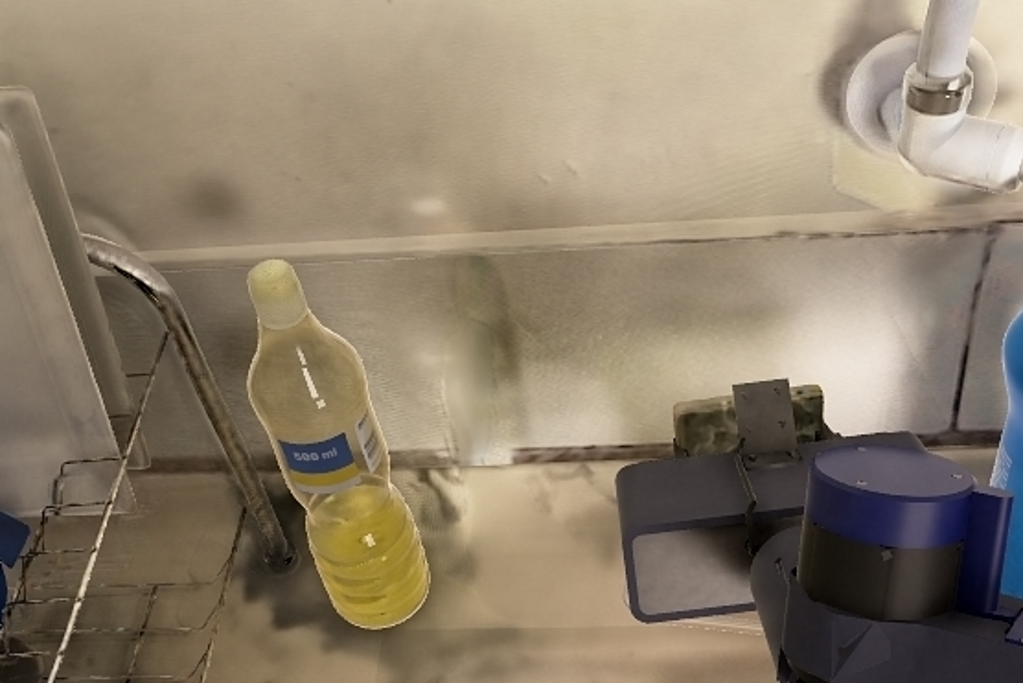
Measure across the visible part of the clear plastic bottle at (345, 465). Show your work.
Real size ≈ 5.6 cm
Edge pixels: (287, 485), (387, 451)
Apparent size = sqrt((387 - 287)^2 + (485 - 451)^2) = 106 px
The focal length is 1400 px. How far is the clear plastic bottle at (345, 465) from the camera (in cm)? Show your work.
Depth = focal length * real size / apparent size = 1400 * 5.6 / 106 = 74.0 cm
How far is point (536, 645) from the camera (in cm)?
81.8
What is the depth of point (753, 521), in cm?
60.4
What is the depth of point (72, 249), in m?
0.653
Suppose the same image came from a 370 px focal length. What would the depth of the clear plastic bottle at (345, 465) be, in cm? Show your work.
Depth = focal length * real size / apparent size = 370 * 5.6 / 106 = 19.5 cm
